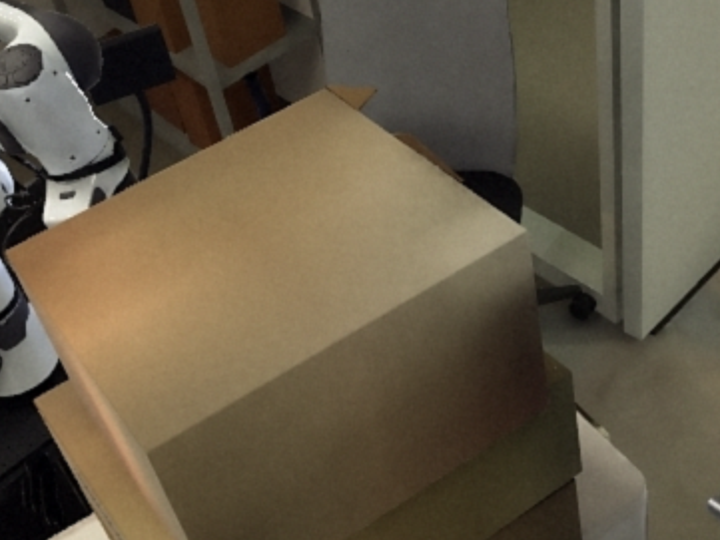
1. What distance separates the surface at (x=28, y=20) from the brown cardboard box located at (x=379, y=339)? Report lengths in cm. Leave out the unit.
90.0
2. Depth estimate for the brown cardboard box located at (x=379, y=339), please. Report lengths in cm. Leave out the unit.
66.9
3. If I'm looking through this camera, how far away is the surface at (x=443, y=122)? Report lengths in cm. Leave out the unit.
290.8
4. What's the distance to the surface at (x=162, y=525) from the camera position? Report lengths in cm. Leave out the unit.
78.0
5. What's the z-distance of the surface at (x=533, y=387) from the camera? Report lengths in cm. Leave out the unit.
77.0
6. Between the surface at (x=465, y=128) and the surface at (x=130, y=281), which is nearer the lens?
surface at (x=130, y=281)
